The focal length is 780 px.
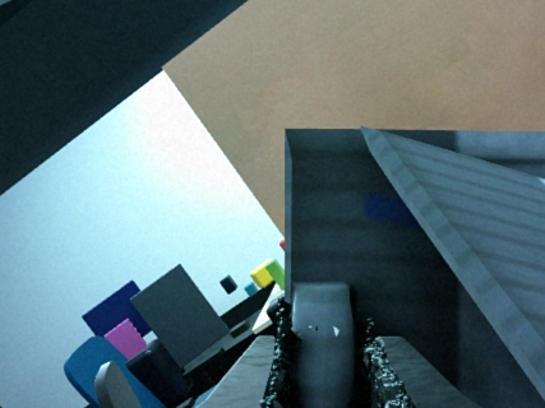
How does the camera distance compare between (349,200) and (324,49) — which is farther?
(324,49)

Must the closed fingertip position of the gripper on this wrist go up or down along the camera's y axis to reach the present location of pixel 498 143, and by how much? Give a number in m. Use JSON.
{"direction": "up", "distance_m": 0.038}

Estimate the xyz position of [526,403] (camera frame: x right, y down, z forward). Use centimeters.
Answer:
(4.8, 3.8, 14.6)

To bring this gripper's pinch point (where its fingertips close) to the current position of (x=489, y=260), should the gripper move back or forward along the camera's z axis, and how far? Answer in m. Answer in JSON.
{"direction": "back", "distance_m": 0.050}

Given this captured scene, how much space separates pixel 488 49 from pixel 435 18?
7.5 cm

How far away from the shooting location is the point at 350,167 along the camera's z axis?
0.144 metres

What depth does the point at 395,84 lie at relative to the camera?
0.979 meters

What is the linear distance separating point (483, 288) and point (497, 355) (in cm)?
6.5

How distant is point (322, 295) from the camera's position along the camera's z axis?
13.7 centimetres

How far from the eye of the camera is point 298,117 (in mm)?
1005

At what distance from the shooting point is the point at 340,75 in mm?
988

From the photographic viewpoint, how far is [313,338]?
129mm

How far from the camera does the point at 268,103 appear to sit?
100.8 cm

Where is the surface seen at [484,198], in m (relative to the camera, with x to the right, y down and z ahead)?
(0.032, -0.001, 0.115)

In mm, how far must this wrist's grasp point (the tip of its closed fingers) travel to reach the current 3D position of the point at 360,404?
15

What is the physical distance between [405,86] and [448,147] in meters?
0.854

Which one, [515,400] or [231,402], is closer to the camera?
[231,402]

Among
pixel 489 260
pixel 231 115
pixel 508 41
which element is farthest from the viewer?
pixel 231 115

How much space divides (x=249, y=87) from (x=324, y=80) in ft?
0.322

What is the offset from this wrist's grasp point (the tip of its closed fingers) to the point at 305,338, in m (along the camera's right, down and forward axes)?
(-0.004, -0.004, -0.011)

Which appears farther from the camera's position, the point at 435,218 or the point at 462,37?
the point at 462,37

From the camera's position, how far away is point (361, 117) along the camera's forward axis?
3.256ft

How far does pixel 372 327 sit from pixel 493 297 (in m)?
0.054

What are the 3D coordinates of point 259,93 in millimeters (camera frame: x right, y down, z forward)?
(-16, -143, 1007)

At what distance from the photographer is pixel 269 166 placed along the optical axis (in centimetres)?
102.1

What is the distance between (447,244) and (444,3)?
913 mm

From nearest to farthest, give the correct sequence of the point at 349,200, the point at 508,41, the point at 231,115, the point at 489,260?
the point at 489,260, the point at 349,200, the point at 508,41, the point at 231,115
